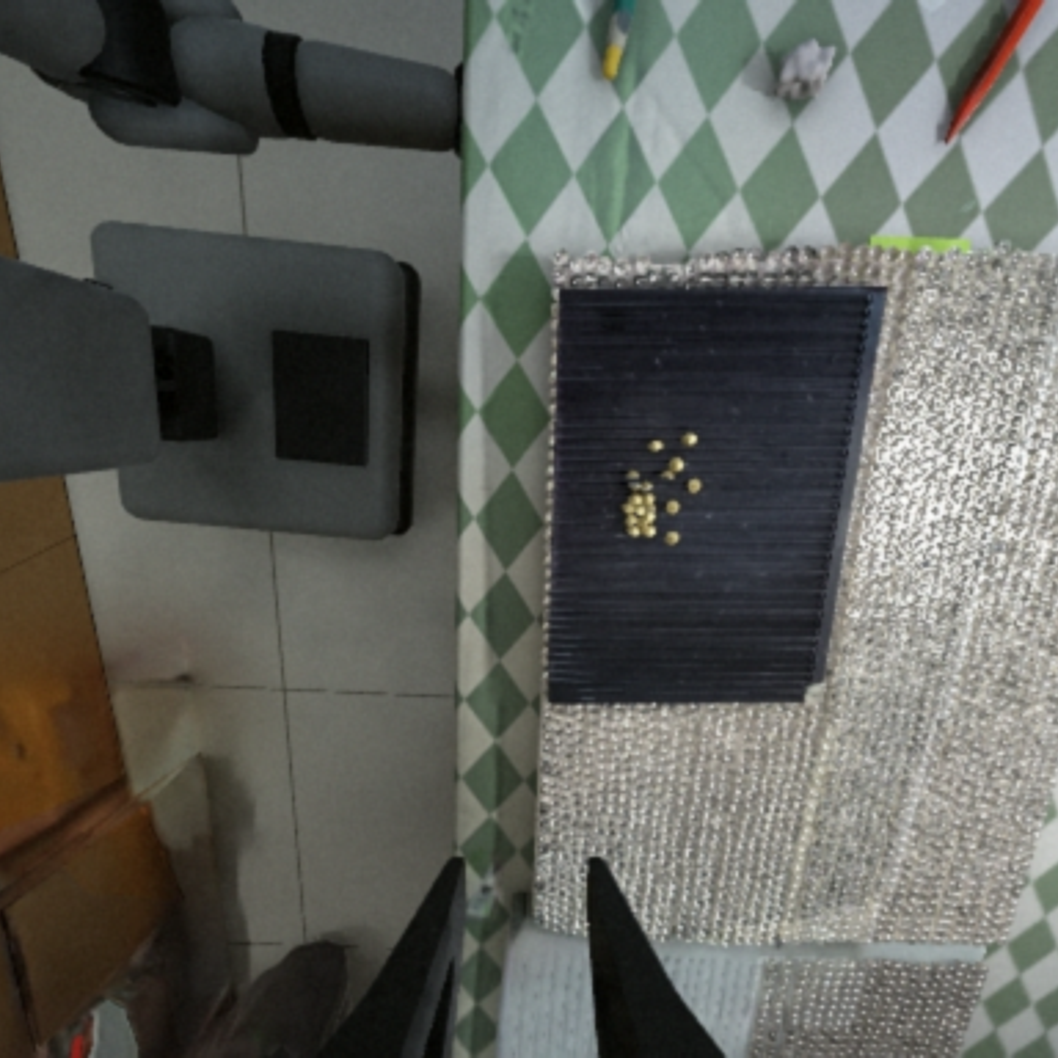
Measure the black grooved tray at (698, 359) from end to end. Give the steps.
Real size ~ 19.9 cm
Endpoints: (710, 702), (722, 286)
Size in pixels = sqrt((722 - 710)**2 + (702 - 286)**2) = 416 px
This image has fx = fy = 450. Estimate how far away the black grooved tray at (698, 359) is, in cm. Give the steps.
Distance from the camera = focal length * real size / size in pixels = 450 * 19.9 / 416 = 21.5 cm
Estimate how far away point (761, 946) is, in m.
0.292
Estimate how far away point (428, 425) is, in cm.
93.5
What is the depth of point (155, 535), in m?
0.987
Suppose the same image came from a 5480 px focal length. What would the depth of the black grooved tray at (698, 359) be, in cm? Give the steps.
Distance from the camera = focal length * real size / size in pixels = 5480 * 19.9 / 416 = 262.1 cm
